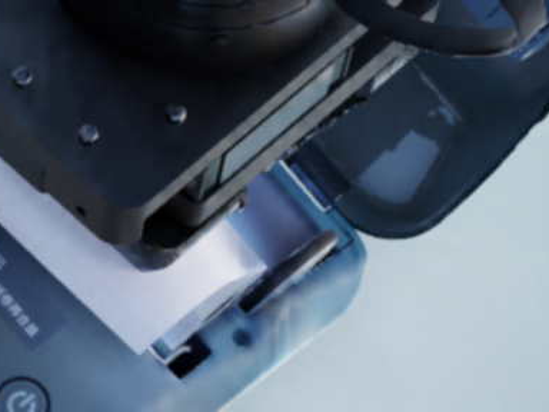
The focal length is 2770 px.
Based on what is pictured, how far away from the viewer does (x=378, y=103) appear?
0.61 m

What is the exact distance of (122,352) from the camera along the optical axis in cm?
54.4

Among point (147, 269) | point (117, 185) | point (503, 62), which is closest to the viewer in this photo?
point (117, 185)

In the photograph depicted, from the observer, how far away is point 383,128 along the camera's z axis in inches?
24.16

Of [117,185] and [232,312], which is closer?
[117,185]

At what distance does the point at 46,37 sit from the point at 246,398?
0.15 metres

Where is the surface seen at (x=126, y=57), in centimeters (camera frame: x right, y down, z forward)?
(-2.6, -2.6, 48.9)

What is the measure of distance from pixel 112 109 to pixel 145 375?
0.258 ft

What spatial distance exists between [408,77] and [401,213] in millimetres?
30

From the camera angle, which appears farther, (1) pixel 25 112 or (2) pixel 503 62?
(2) pixel 503 62

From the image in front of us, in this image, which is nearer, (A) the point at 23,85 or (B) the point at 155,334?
(A) the point at 23,85

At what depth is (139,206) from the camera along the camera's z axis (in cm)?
47.4

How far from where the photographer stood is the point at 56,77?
0.48 meters

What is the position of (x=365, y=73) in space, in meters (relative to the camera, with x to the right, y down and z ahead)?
(0.017, -0.025, 0.520)

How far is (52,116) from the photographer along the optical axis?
1.578ft

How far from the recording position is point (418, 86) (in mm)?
613

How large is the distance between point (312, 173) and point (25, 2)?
12.8cm

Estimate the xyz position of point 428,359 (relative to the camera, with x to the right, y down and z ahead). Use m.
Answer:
(0.036, 0.036, 0.653)

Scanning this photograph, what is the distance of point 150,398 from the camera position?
1.779 feet

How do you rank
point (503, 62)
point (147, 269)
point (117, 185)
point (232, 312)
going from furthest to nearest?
point (503, 62), point (232, 312), point (147, 269), point (117, 185)

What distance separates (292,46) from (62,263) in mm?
75

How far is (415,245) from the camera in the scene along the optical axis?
2.205ft

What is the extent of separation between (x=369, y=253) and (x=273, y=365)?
0.322 feet
